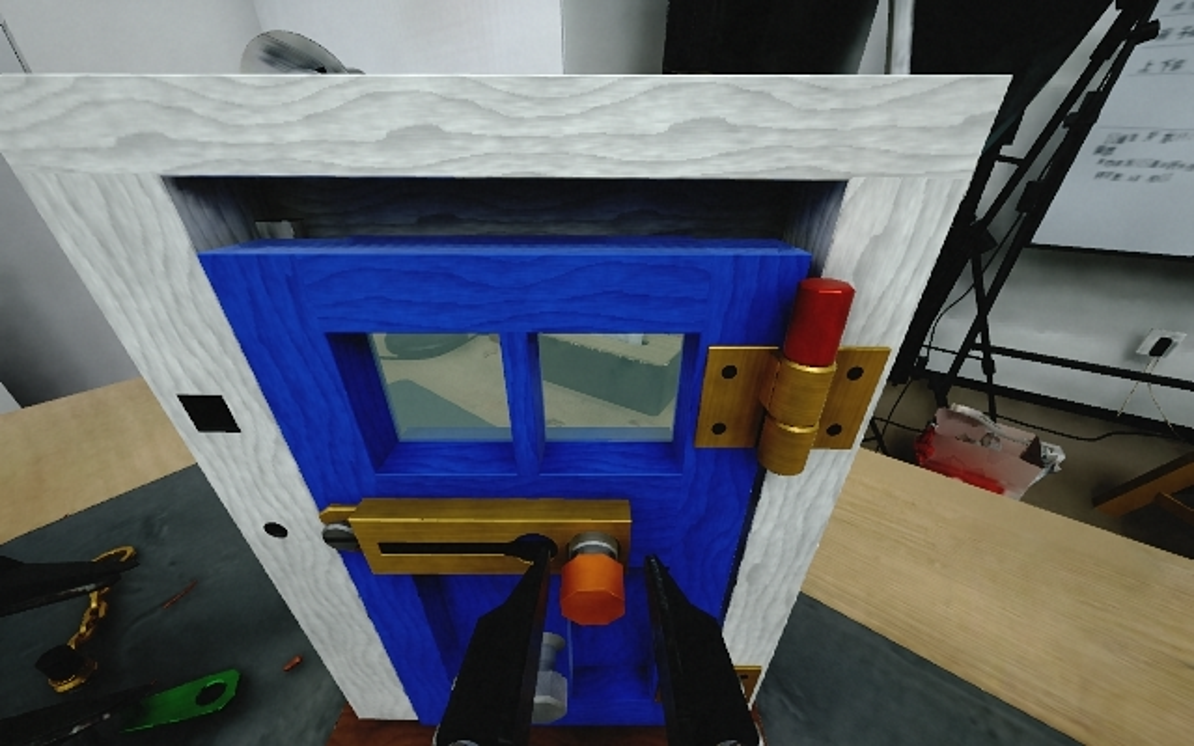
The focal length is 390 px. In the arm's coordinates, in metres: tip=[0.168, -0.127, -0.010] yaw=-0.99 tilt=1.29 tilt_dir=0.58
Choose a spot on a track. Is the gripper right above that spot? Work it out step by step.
Track: pixel (435, 536)
Spot straight below the gripper: (597, 578)
Offset right in the image ~ -0.056 m
Offset up in the image ~ 0.007 m
Image right, in the arm's axes = (cos(yaw), sin(yaw)) = (cos(-0.99), sin(-0.99)) = (0.549, -0.836)
Image up, in the arm's axes = (-sin(yaw), cos(yaw)) = (0.836, 0.549)
Move = offset right * image right + offset up * image up = -0.056 * (0.549, -0.836) + 0.007 * (0.836, 0.549) = (-0.025, 0.051) m
New position = tip + move = (0.168, -0.127) + (-0.025, 0.051) = (0.143, -0.076) m
Length of the move = sqrt((-0.025)**2 + 0.051**2) = 0.057 m
Lined up (within 0.02 m)? 0.057 >= 0.02, so no
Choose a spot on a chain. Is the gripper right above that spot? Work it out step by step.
Chain: pixel (64, 659)
Spot straight below the gripper: (597, 578)
Offset right in the image ~ -0.337 m
Offset up in the image ~ 0.046 m (measured parallel to the ground, though from here the point appears below the landing spot)
Image right, in the arm's axes = (cos(yaw), sin(yaw)) = (cos(-0.99), sin(-0.99)) = (0.549, -0.836)
Image up, in the arm's axes = (-sin(yaw), cos(yaw)) = (0.836, 0.549)
Move = offset right * image right + offset up * image up = -0.337 * (0.549, -0.836) + 0.046 * (0.836, 0.549) = (-0.147, 0.307) m
New position = tip + move = (0.168, -0.127) + (-0.147, 0.307) = (0.021, 0.180) m
Length of the move = sqrt((-0.147)**2 + 0.307**2) = 0.340 m
Lined up (within 0.02 m)? 0.340 >= 0.02, so no
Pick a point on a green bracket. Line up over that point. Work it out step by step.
Green bracket: pixel (157, 711)
Spot straight below the gripper: (597, 578)
Offset right in the image ~ -0.270 m
Offset up in the image ~ 0.026 m (measured parallel to the ground, though from here the point appears below the landing spot)
Image right, in the arm's axes = (cos(yaw), sin(yaw)) = (cos(-0.99), sin(-0.99)) = (0.549, -0.836)
Image up, in the arm's axes = (-sin(yaw), cos(yaw)) = (0.836, 0.549)
Move = offset right * image right + offset up * image up = -0.270 * (0.549, -0.836) + 0.026 * (0.836, 0.549) = (-0.126, 0.240) m
New position = tip + move = (0.168, -0.127) + (-0.126, 0.240) = (0.042, 0.113) m
Length of the move = sqrt((-0.126)**2 + 0.240**2) = 0.271 m
Lined up already (within 0.02 m)? 0.271 >= 0.02, so no
